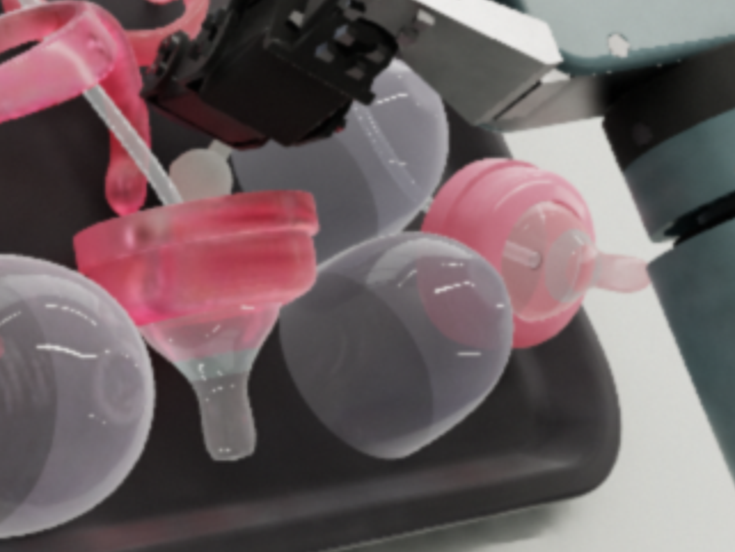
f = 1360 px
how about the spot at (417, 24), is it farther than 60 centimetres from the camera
No

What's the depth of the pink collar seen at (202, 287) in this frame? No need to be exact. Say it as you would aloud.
Thirty-one centimetres

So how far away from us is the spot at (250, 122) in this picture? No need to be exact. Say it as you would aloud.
Thirty-one centimetres

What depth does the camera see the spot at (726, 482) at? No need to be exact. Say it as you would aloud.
Fifty-three centimetres

